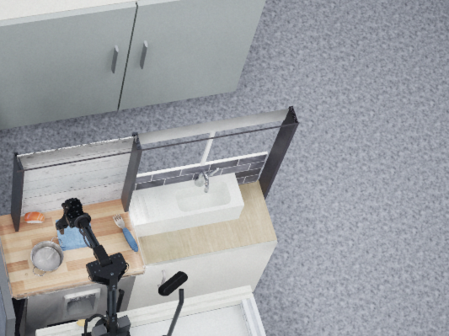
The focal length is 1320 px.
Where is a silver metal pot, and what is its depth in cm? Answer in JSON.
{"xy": [50, 259], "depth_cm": 395.8}
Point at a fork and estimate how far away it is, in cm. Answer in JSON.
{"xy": [134, 243], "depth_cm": 400.3}
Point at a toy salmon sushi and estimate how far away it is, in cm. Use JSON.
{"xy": [29, 219], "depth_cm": 398.3}
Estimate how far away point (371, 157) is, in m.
4.888
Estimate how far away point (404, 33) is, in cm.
516.3
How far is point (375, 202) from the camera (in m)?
4.803
